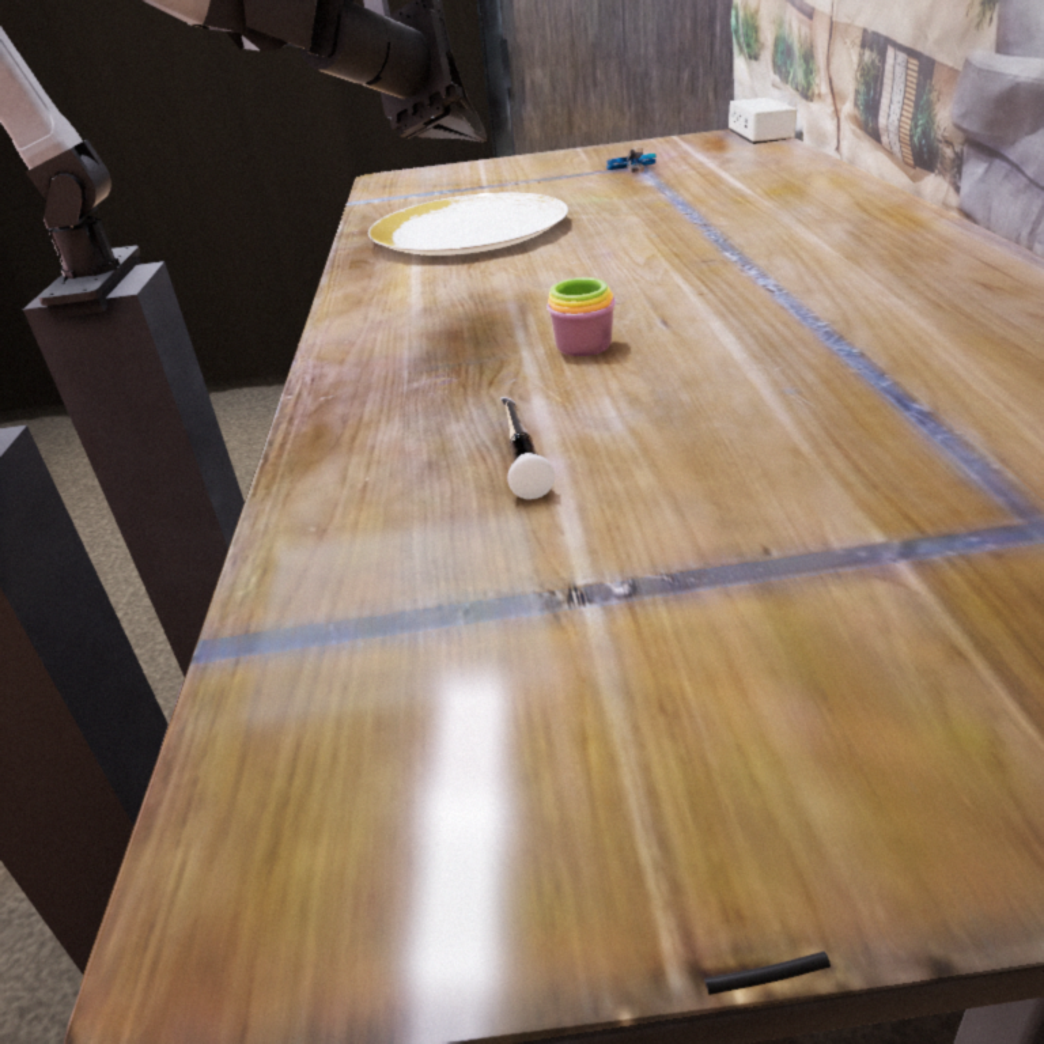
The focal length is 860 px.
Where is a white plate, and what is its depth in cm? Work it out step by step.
Location: (449, 234)
Opposite edges: (368, 235), (566, 213)
Size in the image = √((566 - 368)² + (235 - 213)²) = 199 px
True size ≈ 25.9 cm
Distance from the camera = focal length × true size / size in the image = 860 × 25.9 / 199 = 111.9 cm
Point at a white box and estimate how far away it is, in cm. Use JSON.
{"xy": [779, 124], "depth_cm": 139.0}
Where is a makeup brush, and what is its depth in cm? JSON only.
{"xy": [528, 472], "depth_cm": 55.7}
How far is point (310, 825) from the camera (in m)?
0.37
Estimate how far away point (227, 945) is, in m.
0.33
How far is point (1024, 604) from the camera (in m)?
0.44
